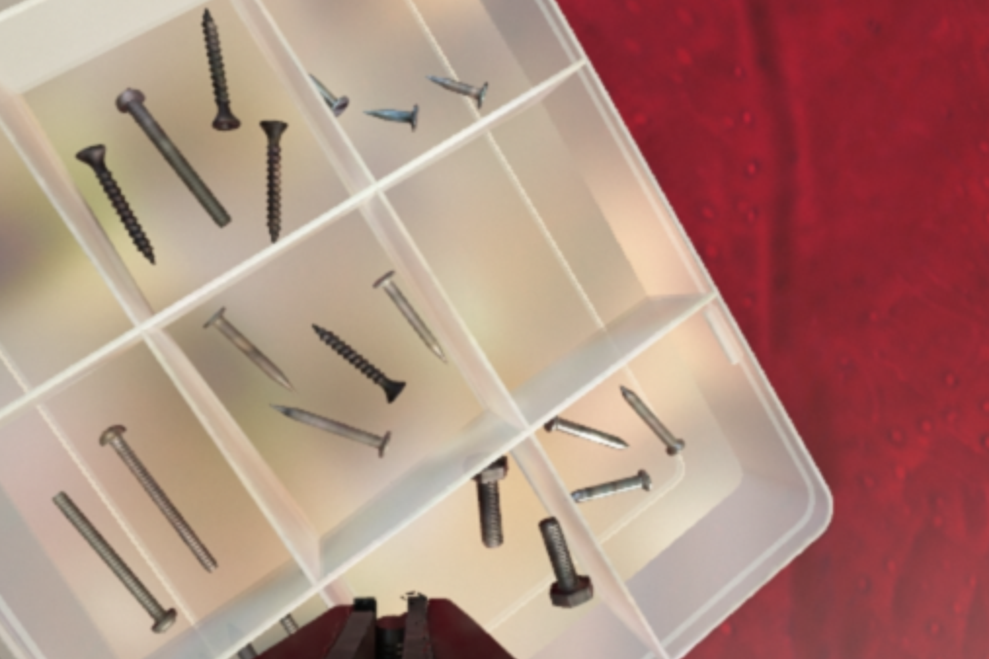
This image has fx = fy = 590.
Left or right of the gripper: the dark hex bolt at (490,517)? Right.
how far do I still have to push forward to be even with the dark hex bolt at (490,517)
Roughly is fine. Roughly 7 cm.
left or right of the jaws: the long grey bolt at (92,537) Left.
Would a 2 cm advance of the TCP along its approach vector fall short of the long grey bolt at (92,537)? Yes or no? Yes.
